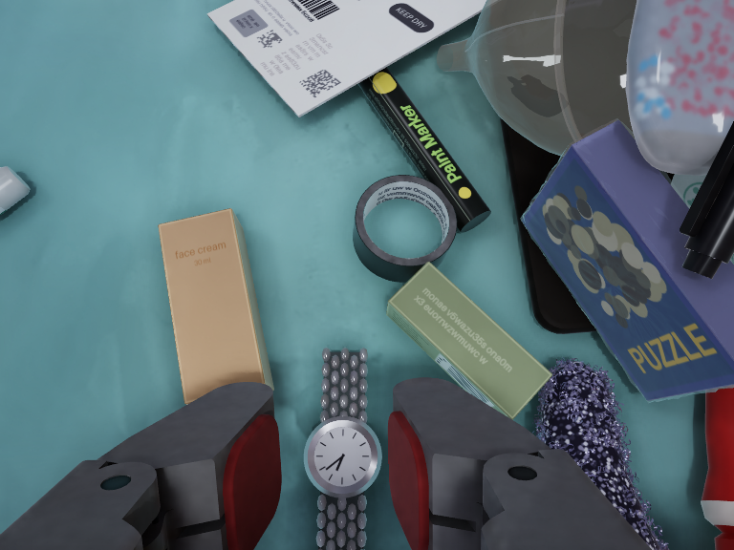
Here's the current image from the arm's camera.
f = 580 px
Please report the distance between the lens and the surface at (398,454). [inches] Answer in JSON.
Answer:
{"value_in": 6.1}
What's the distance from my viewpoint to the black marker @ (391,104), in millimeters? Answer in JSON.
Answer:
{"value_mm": 233}
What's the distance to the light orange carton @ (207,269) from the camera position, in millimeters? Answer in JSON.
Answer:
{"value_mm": 207}
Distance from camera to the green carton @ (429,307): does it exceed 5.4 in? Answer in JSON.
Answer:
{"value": true}
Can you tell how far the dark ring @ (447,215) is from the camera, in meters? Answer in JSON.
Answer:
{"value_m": 0.221}
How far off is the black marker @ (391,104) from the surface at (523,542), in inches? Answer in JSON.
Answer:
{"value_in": 7.0}
